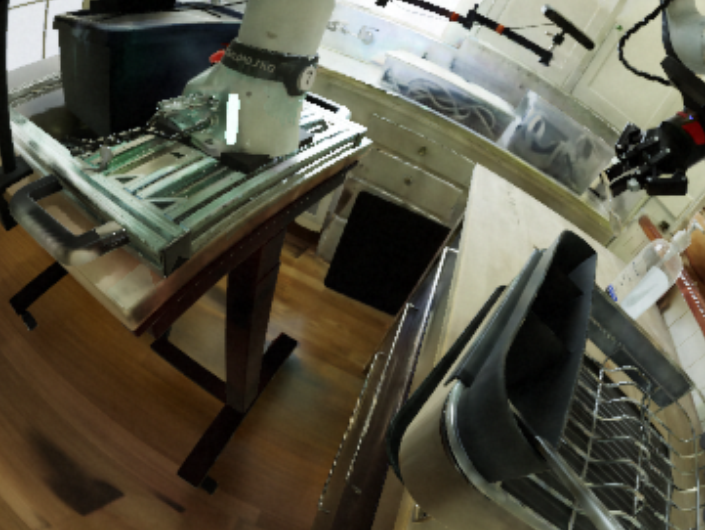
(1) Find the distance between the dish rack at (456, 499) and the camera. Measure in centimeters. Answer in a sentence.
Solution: It's roughly 15.0 cm from the lens.
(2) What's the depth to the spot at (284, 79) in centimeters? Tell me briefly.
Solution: 38.7 cm.
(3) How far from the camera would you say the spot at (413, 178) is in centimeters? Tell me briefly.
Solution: Roughly 136.4 cm.
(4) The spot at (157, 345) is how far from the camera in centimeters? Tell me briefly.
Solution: 106.3 cm, roughly.
